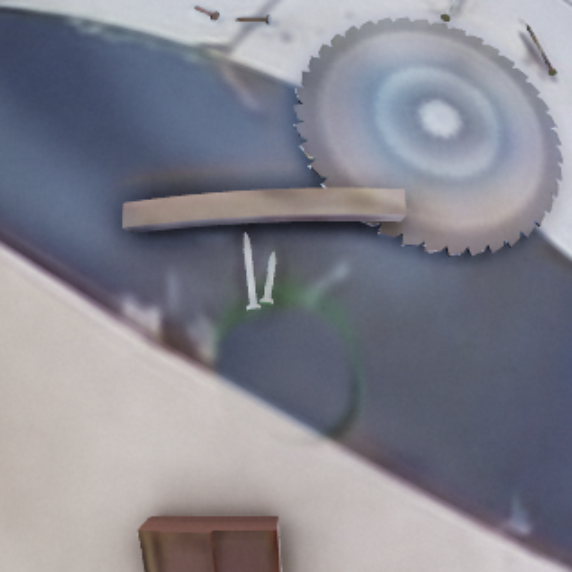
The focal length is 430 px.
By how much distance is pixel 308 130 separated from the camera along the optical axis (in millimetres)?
163

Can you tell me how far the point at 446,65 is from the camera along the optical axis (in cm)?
16.9

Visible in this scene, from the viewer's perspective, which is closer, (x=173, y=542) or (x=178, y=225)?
(x=173, y=542)

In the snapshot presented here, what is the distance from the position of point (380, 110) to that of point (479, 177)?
0.157 ft

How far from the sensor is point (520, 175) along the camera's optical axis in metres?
0.160

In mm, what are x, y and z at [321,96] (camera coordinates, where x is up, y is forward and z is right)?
(79, 166, 14)

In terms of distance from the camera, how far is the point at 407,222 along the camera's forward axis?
6.17 inches

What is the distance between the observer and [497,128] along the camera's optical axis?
0.536 ft

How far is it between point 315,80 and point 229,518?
0.586ft

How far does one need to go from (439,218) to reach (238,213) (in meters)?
0.076

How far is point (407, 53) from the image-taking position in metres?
0.170

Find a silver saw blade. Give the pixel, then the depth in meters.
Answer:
(421,141), 0.162 meters

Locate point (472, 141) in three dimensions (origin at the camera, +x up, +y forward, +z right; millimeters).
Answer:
(64, 162, 76)

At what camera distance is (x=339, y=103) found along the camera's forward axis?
0.542ft

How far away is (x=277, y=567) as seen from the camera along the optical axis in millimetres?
126

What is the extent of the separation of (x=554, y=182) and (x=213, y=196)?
14.3 cm

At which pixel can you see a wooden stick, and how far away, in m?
(254, 207), 0.150 m

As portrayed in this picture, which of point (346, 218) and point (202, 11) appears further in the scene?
point (202, 11)
